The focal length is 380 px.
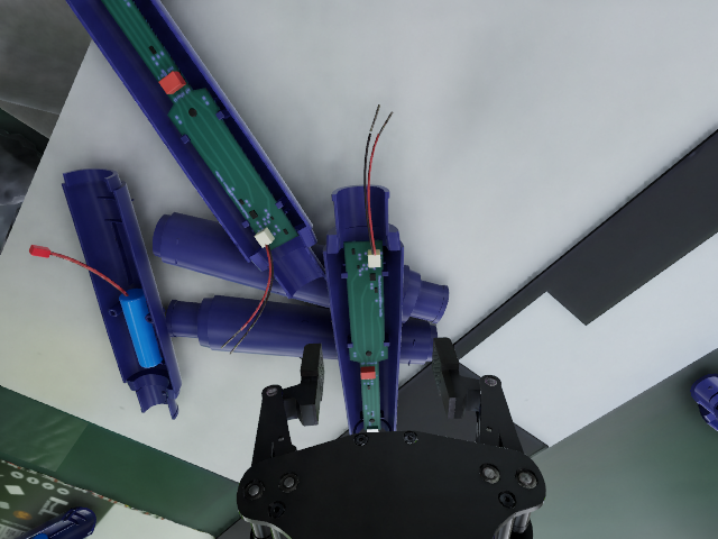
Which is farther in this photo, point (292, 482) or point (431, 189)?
point (431, 189)

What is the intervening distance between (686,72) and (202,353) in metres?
0.31

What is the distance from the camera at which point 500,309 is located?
23.8 centimetres

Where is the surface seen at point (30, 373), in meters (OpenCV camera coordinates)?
(-0.231, 0.073, 0.270)

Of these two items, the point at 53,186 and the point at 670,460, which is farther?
the point at 670,460

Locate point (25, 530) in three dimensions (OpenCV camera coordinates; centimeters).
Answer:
(-32.3, 25.2, 37.0)

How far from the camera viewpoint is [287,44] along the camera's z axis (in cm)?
17.1

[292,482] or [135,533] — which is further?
[135,533]

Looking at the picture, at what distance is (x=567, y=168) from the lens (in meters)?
0.20

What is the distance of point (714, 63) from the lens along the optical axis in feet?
0.57

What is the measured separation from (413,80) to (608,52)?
0.289 feet

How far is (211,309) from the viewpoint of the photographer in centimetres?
22.8

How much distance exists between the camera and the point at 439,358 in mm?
164

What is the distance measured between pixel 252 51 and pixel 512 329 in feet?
0.71

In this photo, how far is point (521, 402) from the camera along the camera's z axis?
0.926ft

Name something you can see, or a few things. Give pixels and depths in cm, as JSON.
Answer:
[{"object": "purple shell", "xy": [276, 227], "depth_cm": 19.1}, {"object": "circuit board shell", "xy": [373, 282], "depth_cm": 19.8}, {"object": "battery shell", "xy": [158, 371], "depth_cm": 26.1}]

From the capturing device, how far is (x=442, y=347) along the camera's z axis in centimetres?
17.0

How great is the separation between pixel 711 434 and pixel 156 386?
1.411 feet
